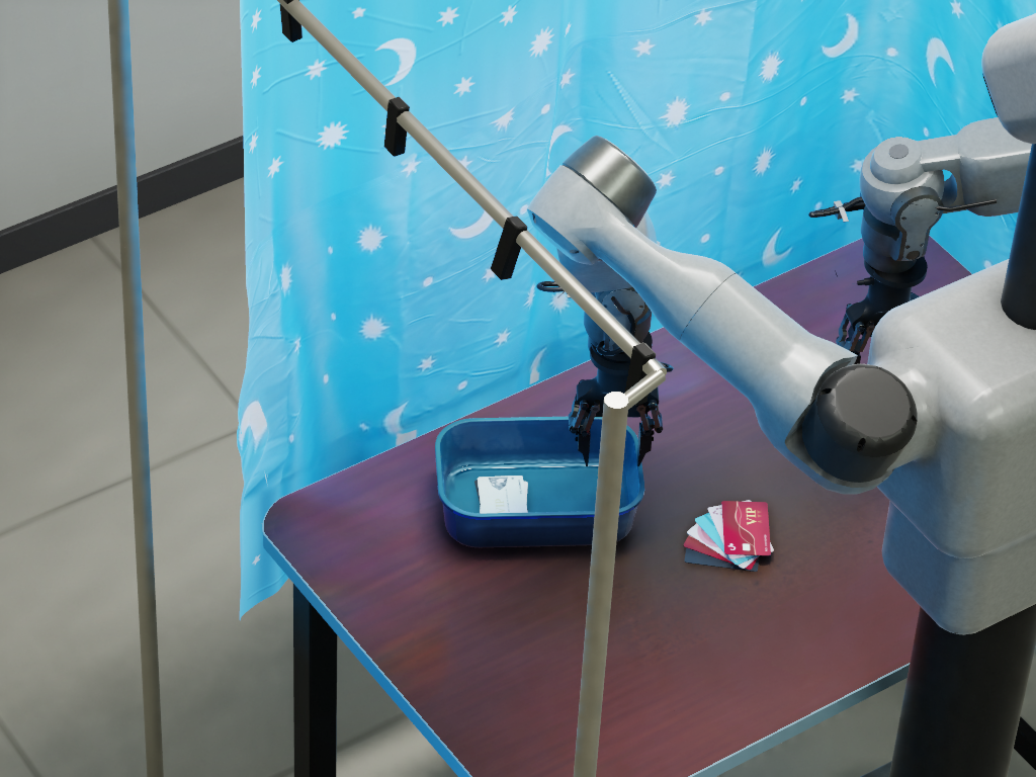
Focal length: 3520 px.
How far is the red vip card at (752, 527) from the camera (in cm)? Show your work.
Real size ≈ 5.4 cm
Edges: (723, 529), (768, 526)
Size in the image = sqrt((768 - 723)^2 + (529 - 526)^2) = 45 px
Distance from the camera = focal length * real size / size in the image = 3520 * 5.4 / 45 = 422.4 cm
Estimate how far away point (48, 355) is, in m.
5.354
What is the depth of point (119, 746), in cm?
480.9
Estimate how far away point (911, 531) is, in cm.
364.4
